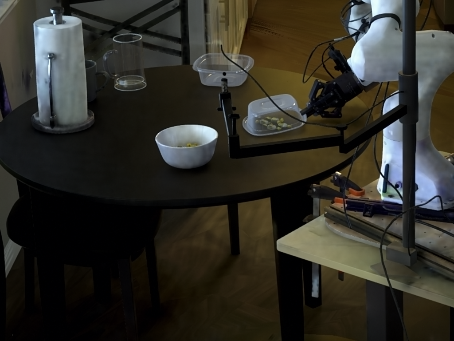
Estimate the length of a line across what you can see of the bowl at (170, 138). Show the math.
Actual size ≈ 14.7 cm
Opposite edges: (158, 146), (215, 146)
Apparent size = 215 − 158 = 57 px
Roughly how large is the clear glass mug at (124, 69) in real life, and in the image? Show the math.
Actual size ≈ 17.3 cm
Opposite edges: (121, 34), (126, 90)
Apparent size = √((126 − 121)² + (90 − 34)²) = 56 px
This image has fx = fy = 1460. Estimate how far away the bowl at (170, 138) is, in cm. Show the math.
Depth = focal length × actual size ÷ apparent size = 1460 × 14.7 ÷ 57 = 376.5 cm
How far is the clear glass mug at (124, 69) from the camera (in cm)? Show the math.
Depth = focal length × actual size ÷ apparent size = 1460 × 17.3 ÷ 56 = 451.0 cm
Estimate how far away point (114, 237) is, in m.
4.086
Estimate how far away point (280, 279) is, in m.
3.835
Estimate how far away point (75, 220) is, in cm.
417.7
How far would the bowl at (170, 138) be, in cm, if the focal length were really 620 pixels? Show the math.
Depth = focal length × actual size ÷ apparent size = 620 × 14.7 ÷ 57 = 159.9 cm
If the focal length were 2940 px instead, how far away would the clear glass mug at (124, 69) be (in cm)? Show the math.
Depth = focal length × actual size ÷ apparent size = 2940 × 17.3 ÷ 56 = 908.2 cm
